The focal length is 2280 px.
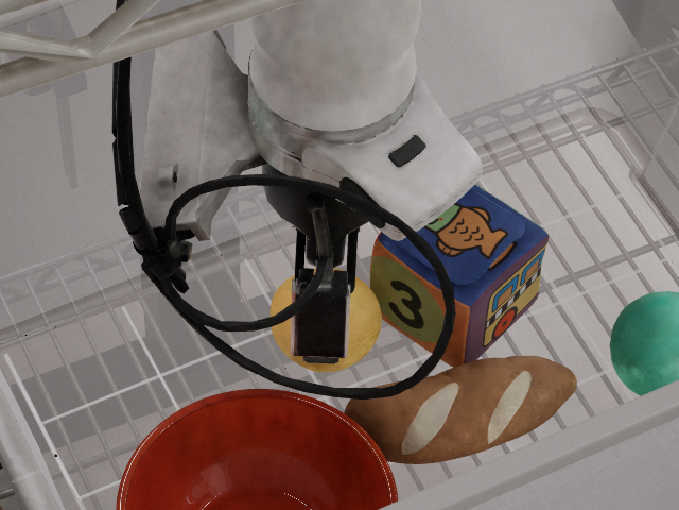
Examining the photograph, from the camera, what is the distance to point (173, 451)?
4.373 feet

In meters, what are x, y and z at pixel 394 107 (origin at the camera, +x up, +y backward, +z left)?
(0.076, -1.184, -0.028)

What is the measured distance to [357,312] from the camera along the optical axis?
1.371 m

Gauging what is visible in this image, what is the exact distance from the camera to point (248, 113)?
122.5 cm

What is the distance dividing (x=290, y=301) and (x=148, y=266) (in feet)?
0.660

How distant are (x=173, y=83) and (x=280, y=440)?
234 millimetres

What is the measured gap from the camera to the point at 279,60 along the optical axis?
3.759 ft

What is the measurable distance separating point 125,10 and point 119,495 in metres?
0.820

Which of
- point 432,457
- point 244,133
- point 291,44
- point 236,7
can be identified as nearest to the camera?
point 236,7

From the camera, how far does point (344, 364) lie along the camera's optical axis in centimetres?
138.4

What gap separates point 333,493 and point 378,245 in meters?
0.152

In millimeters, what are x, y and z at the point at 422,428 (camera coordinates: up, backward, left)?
(-101, -1335, -49)

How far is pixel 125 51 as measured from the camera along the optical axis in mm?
510

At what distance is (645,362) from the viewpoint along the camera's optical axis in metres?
1.362

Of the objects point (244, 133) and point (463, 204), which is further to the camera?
point (463, 204)

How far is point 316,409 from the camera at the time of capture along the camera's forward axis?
1.333 m

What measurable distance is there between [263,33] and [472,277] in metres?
0.271

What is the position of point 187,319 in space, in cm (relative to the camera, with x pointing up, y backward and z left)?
(-3.4, -122.2, 8.2)

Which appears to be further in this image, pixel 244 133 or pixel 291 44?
pixel 244 133

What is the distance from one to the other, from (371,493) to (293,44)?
0.311m

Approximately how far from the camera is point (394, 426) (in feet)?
4.386

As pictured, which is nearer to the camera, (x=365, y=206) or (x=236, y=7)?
(x=236, y=7)

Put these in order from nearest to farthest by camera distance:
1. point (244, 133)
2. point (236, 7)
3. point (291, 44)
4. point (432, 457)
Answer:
point (236, 7) → point (291, 44) → point (244, 133) → point (432, 457)
